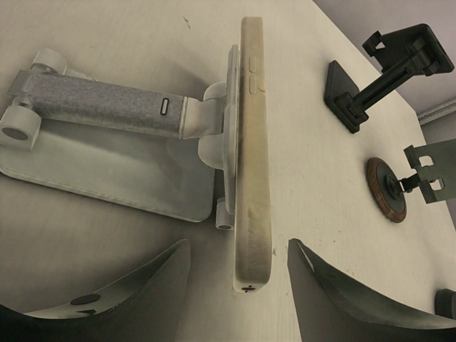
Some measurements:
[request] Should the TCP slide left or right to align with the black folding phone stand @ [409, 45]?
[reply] Right
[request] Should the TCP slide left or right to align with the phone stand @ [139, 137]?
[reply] Left
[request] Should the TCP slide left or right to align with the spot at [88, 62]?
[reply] Left
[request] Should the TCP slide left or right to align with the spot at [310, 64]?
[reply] Right
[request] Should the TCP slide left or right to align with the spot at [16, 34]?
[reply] Left
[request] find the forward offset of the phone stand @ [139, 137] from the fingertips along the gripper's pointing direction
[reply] 2 inches
